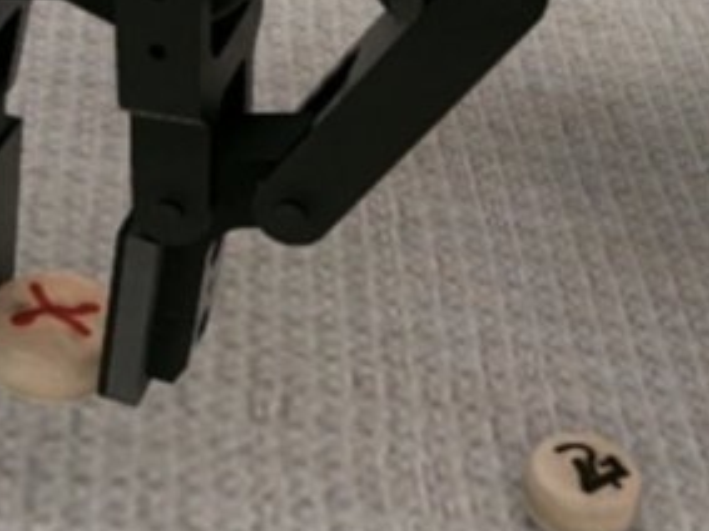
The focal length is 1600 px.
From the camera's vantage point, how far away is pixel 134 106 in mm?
221

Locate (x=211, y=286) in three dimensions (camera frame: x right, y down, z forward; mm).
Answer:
(-23, 3, 261)

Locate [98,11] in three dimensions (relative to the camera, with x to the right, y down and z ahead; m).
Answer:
(-0.036, -0.035, 0.221)

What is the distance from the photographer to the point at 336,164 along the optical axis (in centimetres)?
22.5

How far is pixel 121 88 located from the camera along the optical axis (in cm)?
22.0

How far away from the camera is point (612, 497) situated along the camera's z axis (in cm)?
33.6

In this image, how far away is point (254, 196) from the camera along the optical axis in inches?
9.12

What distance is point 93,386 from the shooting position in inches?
10.54

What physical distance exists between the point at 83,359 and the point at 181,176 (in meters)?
0.046

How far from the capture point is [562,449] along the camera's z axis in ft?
1.129

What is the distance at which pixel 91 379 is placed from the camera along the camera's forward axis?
0.873ft

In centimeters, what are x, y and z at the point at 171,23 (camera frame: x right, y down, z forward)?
(-2.4, -3.2, 21.2)

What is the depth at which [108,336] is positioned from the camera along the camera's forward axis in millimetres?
256

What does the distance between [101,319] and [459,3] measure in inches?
3.76
